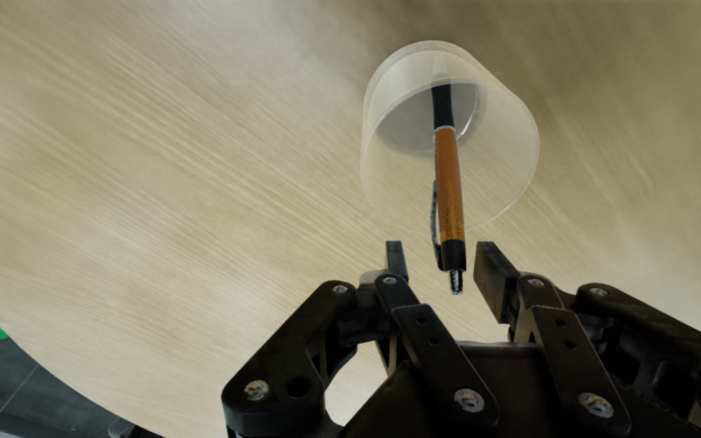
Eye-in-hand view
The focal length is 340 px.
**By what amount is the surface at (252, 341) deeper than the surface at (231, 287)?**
5.8cm

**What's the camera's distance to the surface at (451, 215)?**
16.9cm

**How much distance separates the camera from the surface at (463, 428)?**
6.8cm

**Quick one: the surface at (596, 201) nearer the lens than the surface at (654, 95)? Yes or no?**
no

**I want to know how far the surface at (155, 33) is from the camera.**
21.2cm

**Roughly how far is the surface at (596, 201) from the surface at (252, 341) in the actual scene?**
37.9cm

